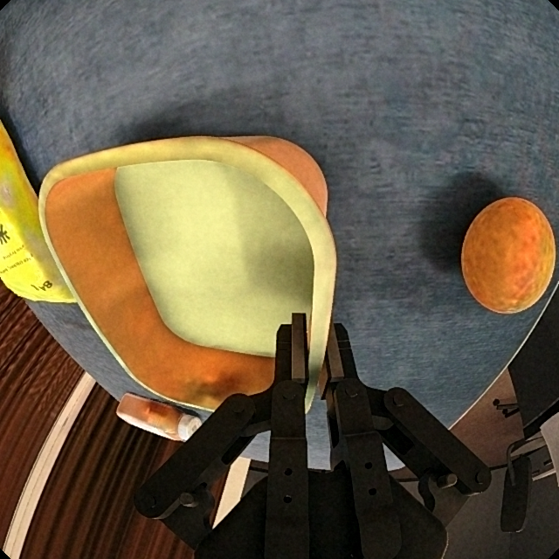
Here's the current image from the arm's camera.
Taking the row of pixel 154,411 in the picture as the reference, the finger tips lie above it.
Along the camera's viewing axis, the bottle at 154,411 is 14 inches out.
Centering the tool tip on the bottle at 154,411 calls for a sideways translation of 8 inches to the left.
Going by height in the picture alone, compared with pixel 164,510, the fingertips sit higher.
